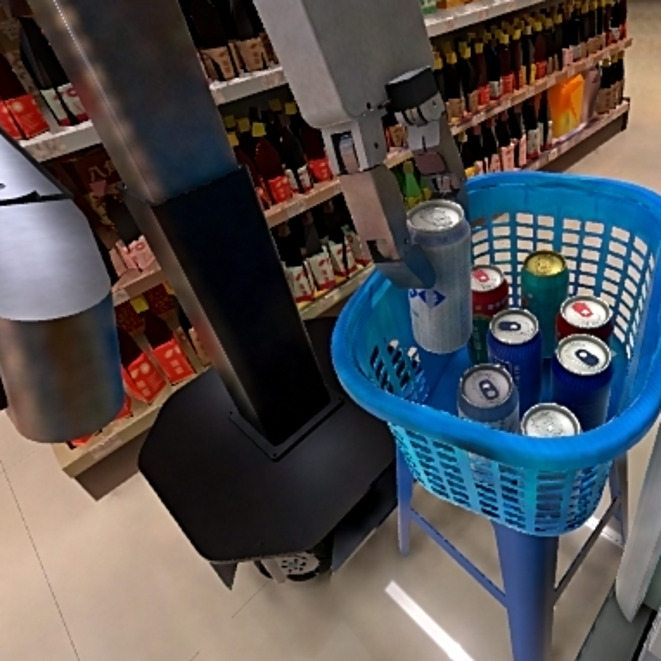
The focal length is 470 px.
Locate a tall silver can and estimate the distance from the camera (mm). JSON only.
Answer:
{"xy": [452, 289], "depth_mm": 438}

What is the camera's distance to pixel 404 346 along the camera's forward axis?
0.588 meters

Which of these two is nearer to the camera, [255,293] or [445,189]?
[445,189]

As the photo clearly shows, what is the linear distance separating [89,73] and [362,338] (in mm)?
420

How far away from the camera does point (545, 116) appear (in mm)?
1776

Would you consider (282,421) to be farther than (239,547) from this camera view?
Yes

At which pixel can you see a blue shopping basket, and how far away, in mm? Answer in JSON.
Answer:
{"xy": [653, 352], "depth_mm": 359}

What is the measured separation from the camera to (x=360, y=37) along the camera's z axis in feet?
1.057

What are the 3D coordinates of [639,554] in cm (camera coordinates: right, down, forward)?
(31.6, 22.2, 44.8)

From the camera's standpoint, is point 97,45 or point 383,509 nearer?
point 97,45

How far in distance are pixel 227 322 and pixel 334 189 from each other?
2.309 feet

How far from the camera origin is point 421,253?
1.317ft

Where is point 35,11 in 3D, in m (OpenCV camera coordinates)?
(-0.319, -0.368, 0.575)

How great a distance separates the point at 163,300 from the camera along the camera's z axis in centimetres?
152.2

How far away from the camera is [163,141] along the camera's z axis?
615 millimetres

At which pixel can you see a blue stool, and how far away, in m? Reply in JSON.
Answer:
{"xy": [537, 601], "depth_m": 0.669}

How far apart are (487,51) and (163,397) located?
62.40 inches

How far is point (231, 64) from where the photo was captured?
1.057m

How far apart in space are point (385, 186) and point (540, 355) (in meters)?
0.303

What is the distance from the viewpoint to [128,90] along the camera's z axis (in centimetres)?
57.0
